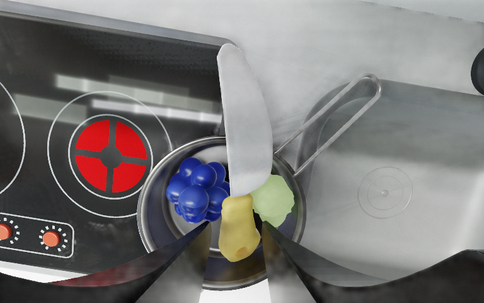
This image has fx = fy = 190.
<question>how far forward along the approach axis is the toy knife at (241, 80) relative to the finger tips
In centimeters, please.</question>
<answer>It's 0.8 centimeters.</answer>
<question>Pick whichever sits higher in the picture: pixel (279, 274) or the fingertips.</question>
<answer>The fingertips are higher in the picture.</answer>
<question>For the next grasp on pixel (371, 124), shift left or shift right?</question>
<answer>Right, no doubt.</answer>
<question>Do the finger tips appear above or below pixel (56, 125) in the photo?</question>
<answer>The finger tips appear below pixel (56, 125) in the photo.</answer>
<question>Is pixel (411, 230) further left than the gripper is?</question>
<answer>No.</answer>
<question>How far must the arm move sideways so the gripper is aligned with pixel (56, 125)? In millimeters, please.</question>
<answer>From here, 126 millimeters to the left.</answer>
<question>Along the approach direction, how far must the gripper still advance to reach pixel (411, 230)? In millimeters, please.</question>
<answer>Still 55 millimeters.</answer>
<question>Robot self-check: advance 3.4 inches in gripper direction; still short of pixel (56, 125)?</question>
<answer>No.</answer>
